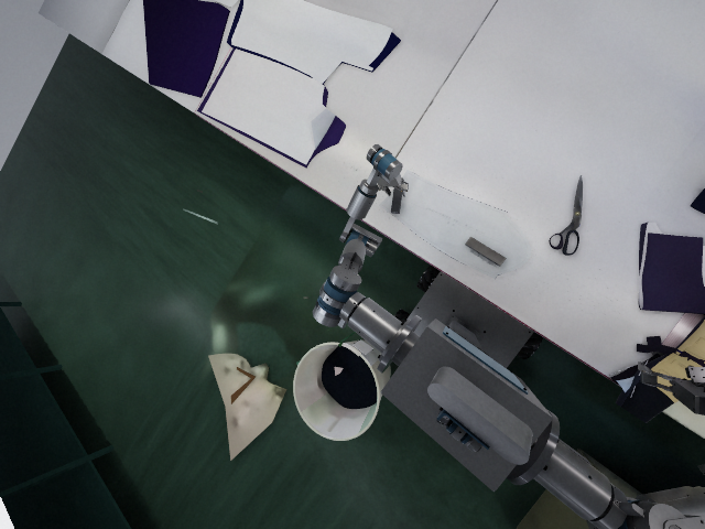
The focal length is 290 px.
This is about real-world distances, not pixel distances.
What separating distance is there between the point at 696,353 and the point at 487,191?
784 millimetres

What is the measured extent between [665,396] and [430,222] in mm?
897

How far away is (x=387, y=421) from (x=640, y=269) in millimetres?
1637

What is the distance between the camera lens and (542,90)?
1.12 meters

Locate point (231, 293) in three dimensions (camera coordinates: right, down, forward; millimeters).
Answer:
(-1059, 256, 2543)

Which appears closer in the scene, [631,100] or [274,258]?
[631,100]

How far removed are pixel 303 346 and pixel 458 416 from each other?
6.362 ft

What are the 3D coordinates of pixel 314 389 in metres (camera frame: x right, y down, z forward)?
(-0.238, 0.782, 1.811)

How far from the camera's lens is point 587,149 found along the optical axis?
104.9 centimetres

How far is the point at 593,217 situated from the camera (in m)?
1.02

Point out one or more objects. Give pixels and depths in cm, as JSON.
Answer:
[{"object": "dark weight bar", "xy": [476, 244], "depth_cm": 111.3}, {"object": "dark purple fabric", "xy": [182, 27], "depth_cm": 187.0}]

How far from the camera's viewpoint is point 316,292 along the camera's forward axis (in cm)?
226.9

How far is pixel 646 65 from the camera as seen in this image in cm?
101.9

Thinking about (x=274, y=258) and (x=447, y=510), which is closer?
(x=447, y=510)

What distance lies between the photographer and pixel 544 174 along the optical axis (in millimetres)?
1087

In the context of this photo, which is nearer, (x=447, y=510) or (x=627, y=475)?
(x=627, y=475)

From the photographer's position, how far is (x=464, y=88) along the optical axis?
4.016 ft

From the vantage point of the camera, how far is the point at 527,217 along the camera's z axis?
1.09 meters
